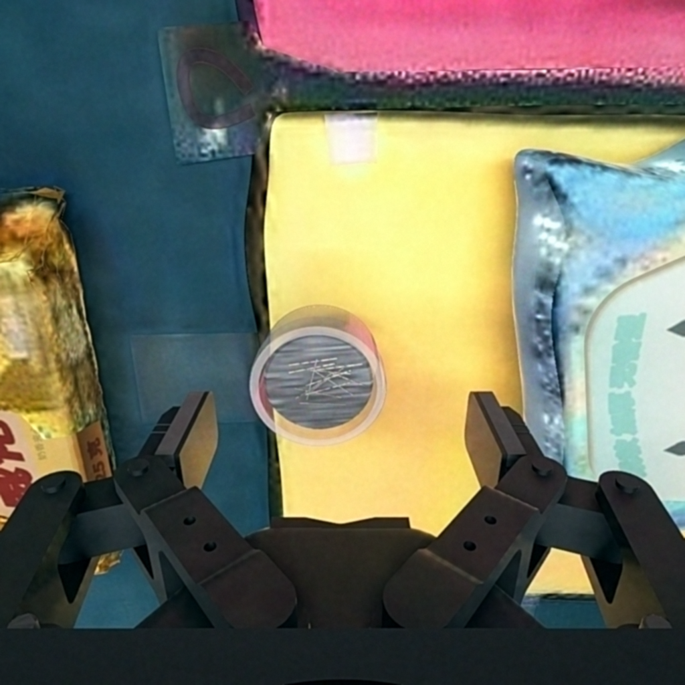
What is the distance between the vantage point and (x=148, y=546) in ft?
0.370

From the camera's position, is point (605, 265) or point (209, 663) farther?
point (605, 265)

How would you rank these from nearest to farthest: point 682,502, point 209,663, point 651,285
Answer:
point 209,663 → point 651,285 → point 682,502

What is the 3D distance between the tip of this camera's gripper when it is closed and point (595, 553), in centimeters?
8.7

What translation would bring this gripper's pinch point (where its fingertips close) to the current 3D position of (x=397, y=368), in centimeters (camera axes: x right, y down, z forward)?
(2.9, -0.8, 9.2)

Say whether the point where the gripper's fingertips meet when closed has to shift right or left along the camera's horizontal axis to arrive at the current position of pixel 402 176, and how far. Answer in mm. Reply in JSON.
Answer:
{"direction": "right", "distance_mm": 28}

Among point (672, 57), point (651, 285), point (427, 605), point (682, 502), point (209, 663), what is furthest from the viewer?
point (682, 502)

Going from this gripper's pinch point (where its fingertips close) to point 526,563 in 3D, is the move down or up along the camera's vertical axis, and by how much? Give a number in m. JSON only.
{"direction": "down", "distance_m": 0.028}

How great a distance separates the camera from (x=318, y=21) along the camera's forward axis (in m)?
0.209

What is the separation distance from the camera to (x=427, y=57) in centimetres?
21.4

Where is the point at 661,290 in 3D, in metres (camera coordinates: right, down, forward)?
(0.122, -0.020, 0.194)

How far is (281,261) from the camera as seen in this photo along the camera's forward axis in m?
0.247

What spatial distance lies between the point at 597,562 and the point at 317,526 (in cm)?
7.1

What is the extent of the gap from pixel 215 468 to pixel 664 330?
0.237 m

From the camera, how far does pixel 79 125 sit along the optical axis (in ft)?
0.741

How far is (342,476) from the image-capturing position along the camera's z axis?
0.974 feet

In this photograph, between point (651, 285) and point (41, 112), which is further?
point (41, 112)

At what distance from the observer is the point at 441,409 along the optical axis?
0.917 ft

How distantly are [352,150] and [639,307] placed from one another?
0.135 metres

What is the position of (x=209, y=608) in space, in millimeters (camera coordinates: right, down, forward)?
(-23, 46, 87)

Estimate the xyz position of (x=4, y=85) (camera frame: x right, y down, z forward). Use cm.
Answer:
(-14.6, -11.1, 22.0)

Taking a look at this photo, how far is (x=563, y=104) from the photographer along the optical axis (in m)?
0.220

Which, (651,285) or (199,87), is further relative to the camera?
(199,87)

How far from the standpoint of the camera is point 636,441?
0.723 feet

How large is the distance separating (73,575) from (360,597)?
0.073 meters

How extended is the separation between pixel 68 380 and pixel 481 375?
0.206 meters

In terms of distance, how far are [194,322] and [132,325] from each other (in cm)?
3.3
